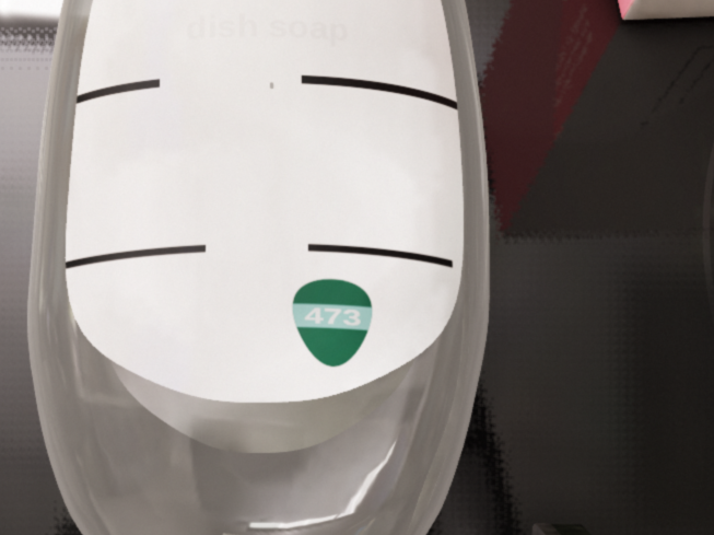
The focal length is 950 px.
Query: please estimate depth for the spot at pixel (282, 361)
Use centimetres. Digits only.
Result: 15.3
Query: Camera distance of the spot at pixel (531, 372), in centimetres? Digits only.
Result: 21.2
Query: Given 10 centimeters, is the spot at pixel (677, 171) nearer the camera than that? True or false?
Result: False
